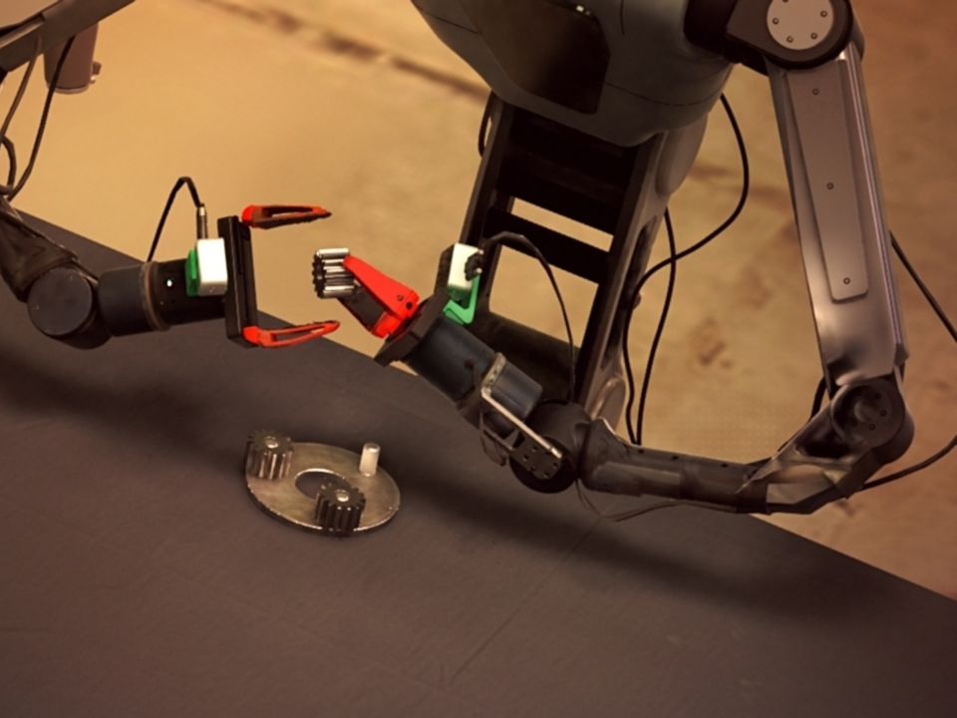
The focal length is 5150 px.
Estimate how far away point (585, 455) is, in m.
4.431
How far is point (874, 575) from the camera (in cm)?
456.5
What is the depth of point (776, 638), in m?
4.450
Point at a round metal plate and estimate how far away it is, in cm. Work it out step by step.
Position in the image: (282, 500)
Opposite edges: (246, 490), (398, 490)
Apparent size = 398 − 246 = 152 px
True size ≈ 13.9 cm
Depth = focal length × true size ÷ apparent size = 5150 × 13.9 ÷ 152 = 471.0 cm
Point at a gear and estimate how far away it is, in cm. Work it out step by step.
Position in the image: (325, 503)
Opposite edges: (316, 502), (363, 512)
Apparent size = √((363 − 316)² + (512 − 502)²) = 48 px
True size ≈ 4.2 cm
Depth = focal length × true size ÷ apparent size = 5150 × 4.2 ÷ 48 = 450.6 cm
